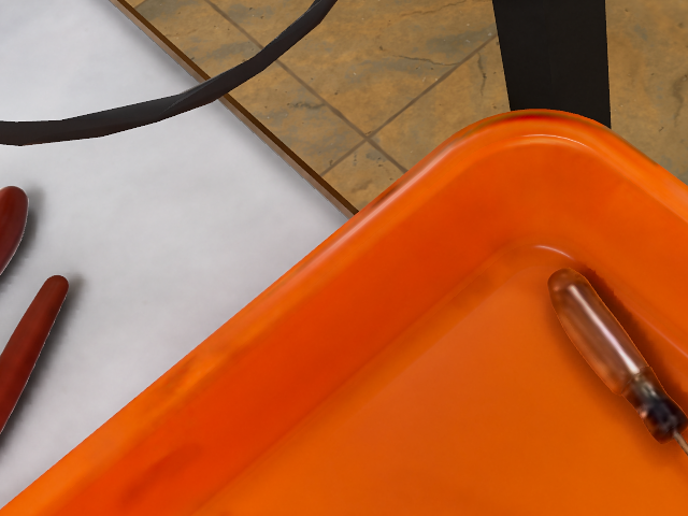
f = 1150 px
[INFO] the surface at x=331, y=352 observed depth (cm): 33
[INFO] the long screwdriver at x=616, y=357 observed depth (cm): 31
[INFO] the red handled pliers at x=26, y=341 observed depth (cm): 37
